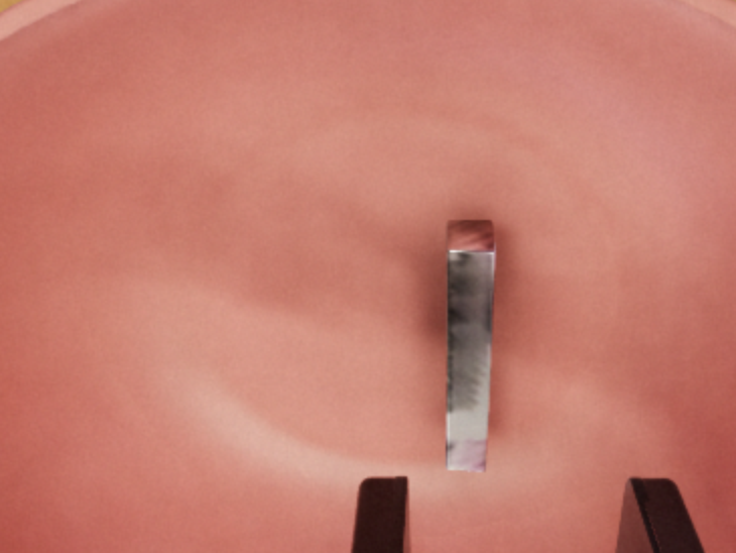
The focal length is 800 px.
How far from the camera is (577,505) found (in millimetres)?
186

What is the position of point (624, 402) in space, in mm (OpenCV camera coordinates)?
(59, 29, 178)

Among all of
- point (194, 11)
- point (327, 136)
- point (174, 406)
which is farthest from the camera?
point (174, 406)

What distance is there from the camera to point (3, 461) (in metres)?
0.155

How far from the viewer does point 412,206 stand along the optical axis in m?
0.160

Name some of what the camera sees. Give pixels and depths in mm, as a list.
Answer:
- short bar (470, 321): 157 mm

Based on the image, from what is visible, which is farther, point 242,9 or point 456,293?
point 456,293

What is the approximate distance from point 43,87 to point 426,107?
6.4 centimetres

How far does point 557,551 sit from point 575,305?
0.063 metres

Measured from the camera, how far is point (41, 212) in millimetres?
143

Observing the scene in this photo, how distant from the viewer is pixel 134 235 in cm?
16.1

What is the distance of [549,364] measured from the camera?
17.9 centimetres

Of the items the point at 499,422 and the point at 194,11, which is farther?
the point at 499,422

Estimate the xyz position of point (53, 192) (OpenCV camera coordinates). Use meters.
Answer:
(-0.053, -0.013, 0.142)

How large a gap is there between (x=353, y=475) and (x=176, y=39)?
0.114 meters

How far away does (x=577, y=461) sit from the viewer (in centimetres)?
18.6

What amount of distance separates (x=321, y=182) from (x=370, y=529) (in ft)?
0.248

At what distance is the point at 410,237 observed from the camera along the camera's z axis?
0.537ft
